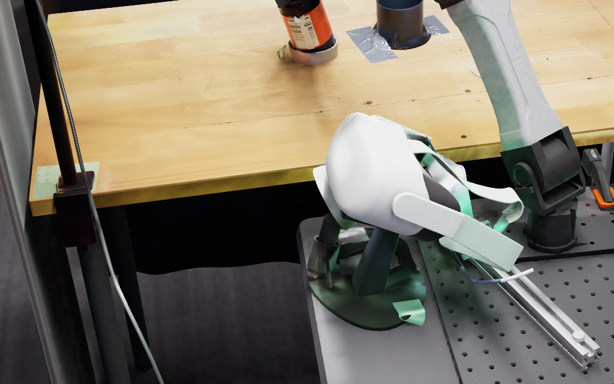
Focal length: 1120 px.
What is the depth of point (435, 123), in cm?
170.7
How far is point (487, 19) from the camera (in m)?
1.361
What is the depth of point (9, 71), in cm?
176.1
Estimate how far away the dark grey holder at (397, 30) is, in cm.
194.9
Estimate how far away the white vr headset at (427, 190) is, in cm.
137.5
